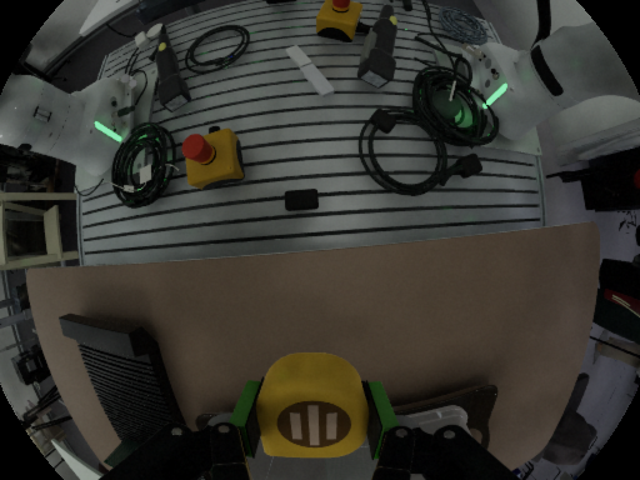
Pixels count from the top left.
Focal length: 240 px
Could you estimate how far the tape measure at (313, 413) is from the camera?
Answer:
About 9.0 cm
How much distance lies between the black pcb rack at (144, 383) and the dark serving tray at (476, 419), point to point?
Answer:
About 46.1 cm
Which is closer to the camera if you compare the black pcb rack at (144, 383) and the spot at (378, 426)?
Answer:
The spot at (378, 426)
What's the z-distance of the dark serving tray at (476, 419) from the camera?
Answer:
About 22.8 cm
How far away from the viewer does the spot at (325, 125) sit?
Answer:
About 36.2 cm
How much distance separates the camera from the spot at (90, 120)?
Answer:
About 23.7 cm
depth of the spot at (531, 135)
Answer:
About 35.4 cm
